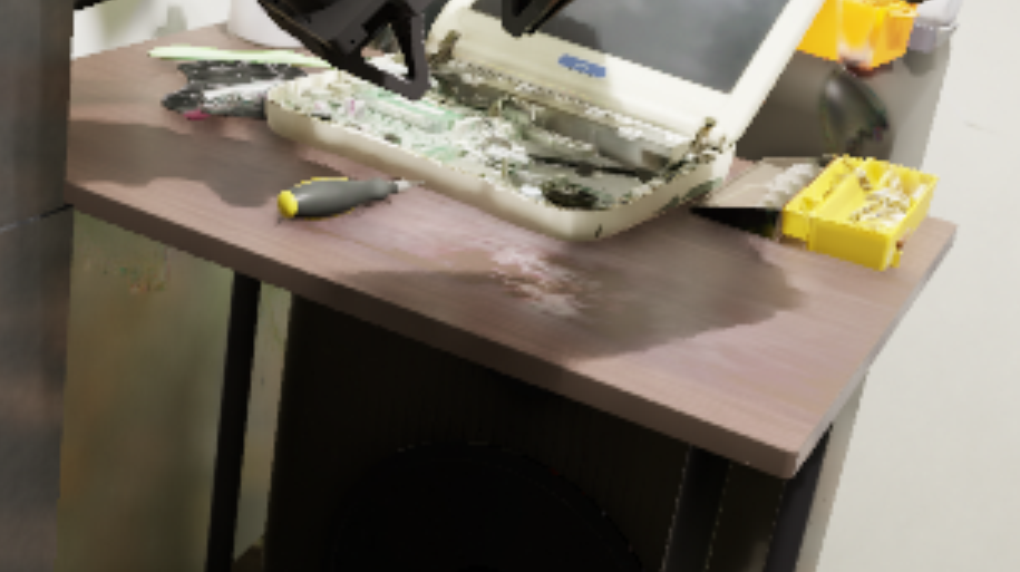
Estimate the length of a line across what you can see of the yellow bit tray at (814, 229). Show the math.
True size ~ 8.4 cm
Opposite edges: (803, 192), (919, 226)
Size in the image = sqrt((919 - 803)**2 + (226 - 192)**2) = 121 px
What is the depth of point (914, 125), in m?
1.333
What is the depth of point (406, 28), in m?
0.946
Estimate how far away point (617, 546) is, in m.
1.361
